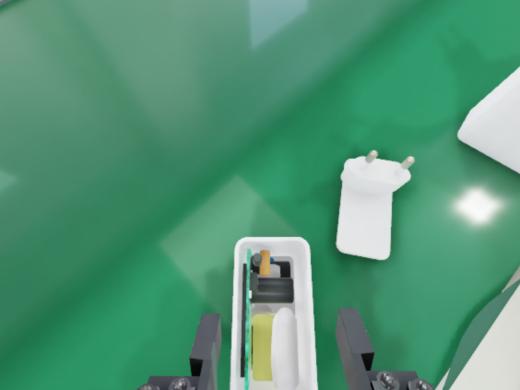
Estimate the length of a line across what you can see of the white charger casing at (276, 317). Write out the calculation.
Actual size ≈ 3.0 cm
Edge pixels: (232, 317), (313, 317)
Size in the image = 313 - 232 = 81 px
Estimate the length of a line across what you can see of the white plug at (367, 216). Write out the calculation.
Actual size ≈ 5.5 cm
Edge pixels: (360, 256), (379, 159)
Size in the image = sqrt((379 - 360)^2 + (256 - 159)^2) = 99 px
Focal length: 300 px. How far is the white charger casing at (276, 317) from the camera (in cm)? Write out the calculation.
Depth = focal length * actual size / size in the image = 300 * 3.0 / 81 = 11.1 cm
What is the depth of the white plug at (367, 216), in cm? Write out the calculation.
Depth = focal length * actual size / size in the image = 300 * 5.5 / 99 = 16.7 cm
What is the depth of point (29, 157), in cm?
19.4
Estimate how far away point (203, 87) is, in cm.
21.5
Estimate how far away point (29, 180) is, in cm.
18.8
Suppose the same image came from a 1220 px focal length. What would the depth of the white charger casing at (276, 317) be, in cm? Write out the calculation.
Depth = focal length * actual size / size in the image = 1220 * 3.0 / 81 = 45.2 cm
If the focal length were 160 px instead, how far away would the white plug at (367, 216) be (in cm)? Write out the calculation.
Depth = focal length * actual size / size in the image = 160 * 5.5 / 99 = 8.9 cm
